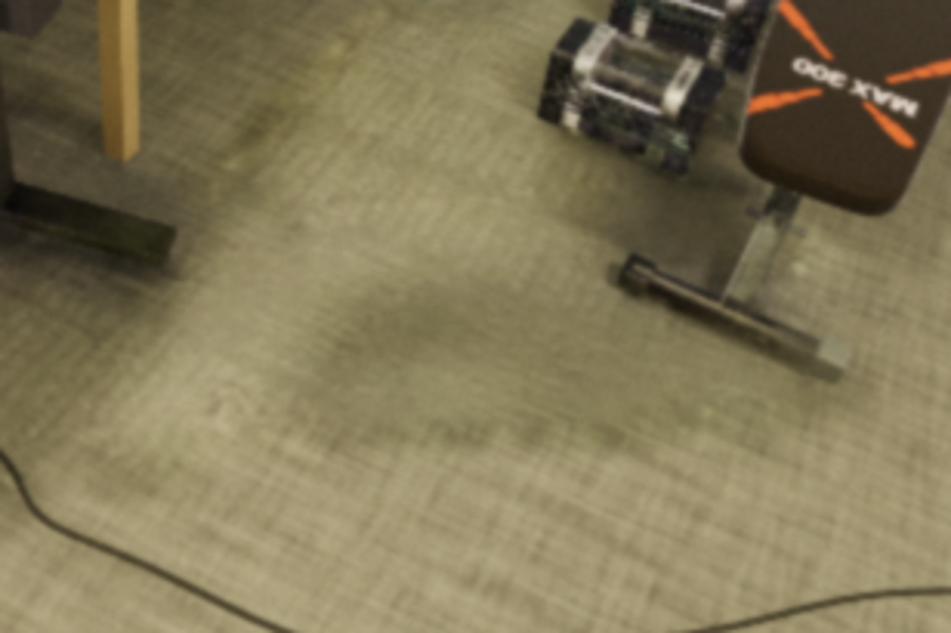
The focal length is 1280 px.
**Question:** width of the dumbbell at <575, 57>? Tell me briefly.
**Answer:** Edge to edge, the dumbbell at <575, 57> spans about 0.19 metres.

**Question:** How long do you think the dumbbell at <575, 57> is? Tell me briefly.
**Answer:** The length of the dumbbell at <575, 57> is about 0.31 metres.

